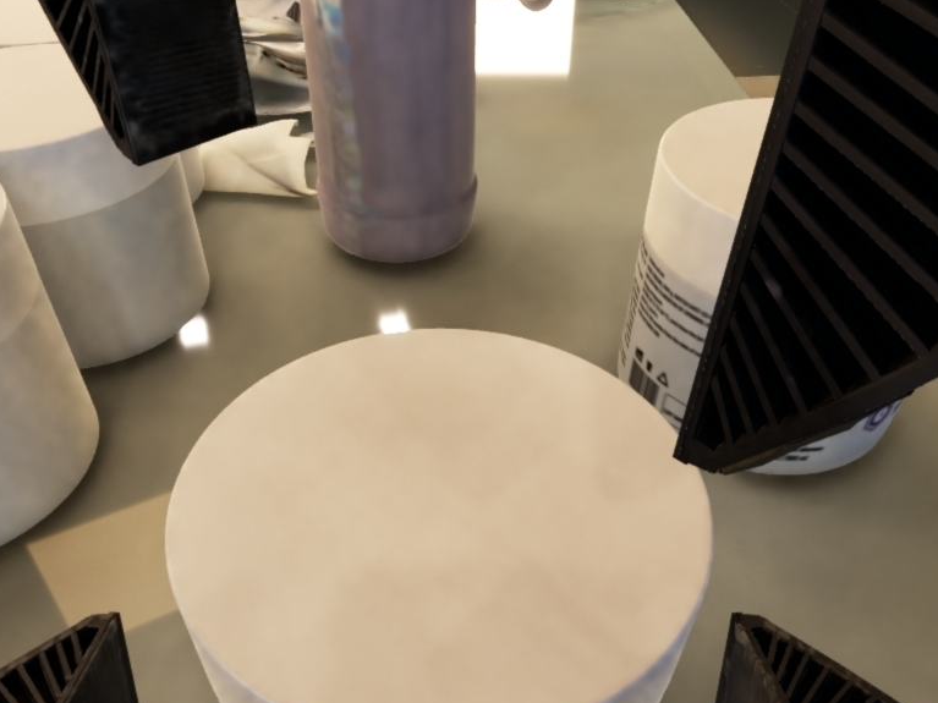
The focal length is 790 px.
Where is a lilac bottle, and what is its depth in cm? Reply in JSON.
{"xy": [385, 177], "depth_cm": 33.7}
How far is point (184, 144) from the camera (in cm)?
14.4
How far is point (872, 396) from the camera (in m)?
0.068
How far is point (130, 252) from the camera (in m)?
0.295
